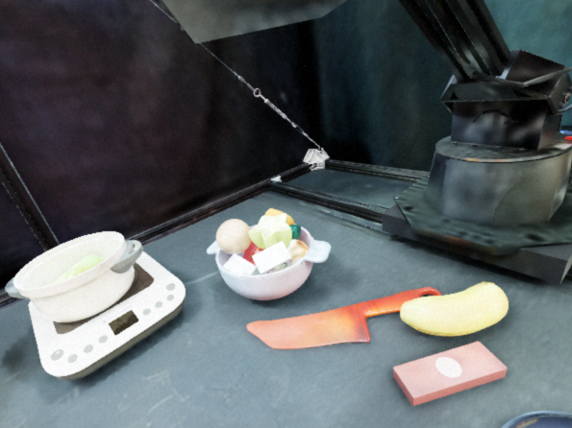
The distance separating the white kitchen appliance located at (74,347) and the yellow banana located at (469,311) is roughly three hundred seventy-one millimetres.
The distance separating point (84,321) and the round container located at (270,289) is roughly two hundred twelve millimetres.
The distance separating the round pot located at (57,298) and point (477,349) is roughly three hundred ninety-three millimetres.
